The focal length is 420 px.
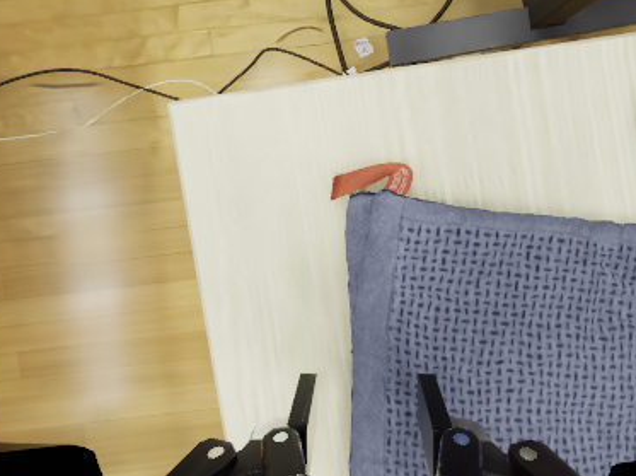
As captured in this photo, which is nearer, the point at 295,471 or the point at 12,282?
the point at 295,471

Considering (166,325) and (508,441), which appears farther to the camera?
(166,325)

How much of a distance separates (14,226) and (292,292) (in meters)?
1.001

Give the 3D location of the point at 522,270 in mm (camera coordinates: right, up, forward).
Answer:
(93, -13, 185)

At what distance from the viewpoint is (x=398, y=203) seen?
0.603ft

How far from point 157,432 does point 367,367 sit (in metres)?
0.975

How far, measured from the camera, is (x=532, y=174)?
0.181m

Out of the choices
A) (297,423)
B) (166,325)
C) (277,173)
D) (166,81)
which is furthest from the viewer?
(166,325)

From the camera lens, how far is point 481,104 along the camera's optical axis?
17.6 cm

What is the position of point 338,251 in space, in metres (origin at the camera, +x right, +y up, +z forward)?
(0.011, -0.005, 0.196)

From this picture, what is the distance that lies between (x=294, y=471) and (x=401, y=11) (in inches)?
35.00

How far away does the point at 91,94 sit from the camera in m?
0.904

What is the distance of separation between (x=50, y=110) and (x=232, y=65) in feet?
1.316

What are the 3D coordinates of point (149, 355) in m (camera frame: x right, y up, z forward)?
(-0.357, -0.242, 1.000)

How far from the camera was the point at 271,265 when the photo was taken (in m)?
0.200

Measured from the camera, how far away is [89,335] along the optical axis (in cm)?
100.4

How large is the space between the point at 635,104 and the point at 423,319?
0.137 meters

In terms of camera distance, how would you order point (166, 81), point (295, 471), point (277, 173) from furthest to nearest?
1. point (166, 81)
2. point (277, 173)
3. point (295, 471)

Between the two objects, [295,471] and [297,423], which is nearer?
[295,471]

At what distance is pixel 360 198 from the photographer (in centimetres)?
18.6

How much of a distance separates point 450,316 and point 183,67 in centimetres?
86.4

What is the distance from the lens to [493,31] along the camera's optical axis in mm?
710

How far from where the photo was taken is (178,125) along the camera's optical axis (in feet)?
0.626
